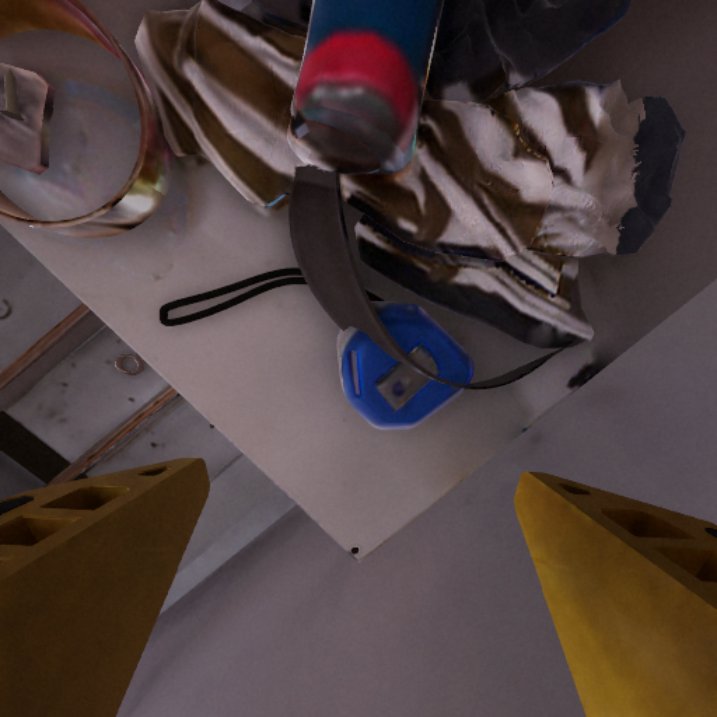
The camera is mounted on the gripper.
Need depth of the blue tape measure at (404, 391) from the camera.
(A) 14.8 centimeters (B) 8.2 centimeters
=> A
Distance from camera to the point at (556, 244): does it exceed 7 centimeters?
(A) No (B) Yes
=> B
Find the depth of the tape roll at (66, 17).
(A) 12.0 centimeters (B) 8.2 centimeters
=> A
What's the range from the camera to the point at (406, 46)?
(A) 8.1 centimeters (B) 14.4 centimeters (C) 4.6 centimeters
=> A
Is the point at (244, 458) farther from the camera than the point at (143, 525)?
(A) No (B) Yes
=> B
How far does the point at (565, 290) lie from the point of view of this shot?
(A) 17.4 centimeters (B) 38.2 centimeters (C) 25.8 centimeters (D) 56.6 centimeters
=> A
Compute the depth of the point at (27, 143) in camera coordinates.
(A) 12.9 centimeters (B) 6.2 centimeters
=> A
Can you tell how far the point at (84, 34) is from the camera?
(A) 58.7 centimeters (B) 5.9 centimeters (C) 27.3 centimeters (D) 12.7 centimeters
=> D
